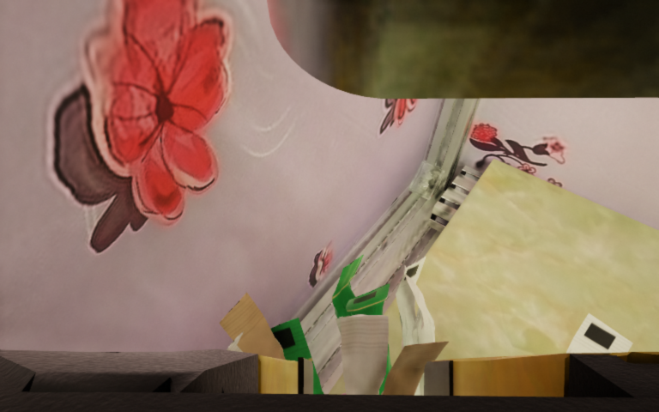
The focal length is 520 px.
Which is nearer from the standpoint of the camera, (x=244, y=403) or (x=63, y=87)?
(x=244, y=403)

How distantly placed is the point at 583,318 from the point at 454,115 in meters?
0.241

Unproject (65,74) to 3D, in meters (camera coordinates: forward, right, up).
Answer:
(0.165, -0.083, 0.041)

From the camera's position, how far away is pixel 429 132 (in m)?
0.574

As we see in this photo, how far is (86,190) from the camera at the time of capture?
193 mm

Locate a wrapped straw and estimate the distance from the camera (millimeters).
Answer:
(364, 365), 132 millimeters

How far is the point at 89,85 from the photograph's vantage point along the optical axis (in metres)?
0.174

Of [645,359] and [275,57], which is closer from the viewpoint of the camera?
[645,359]

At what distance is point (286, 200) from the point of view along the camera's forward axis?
343mm

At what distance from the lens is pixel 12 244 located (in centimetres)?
17.6

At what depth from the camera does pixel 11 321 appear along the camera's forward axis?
7.51 inches

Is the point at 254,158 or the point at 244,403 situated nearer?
the point at 244,403

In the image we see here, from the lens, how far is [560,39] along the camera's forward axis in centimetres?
2.5

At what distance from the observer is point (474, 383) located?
7.8cm

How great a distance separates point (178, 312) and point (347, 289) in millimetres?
145

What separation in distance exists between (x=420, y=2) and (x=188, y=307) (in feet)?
0.963

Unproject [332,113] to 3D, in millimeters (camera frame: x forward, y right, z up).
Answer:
(344, 2, 61)

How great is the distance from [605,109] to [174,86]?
436 mm
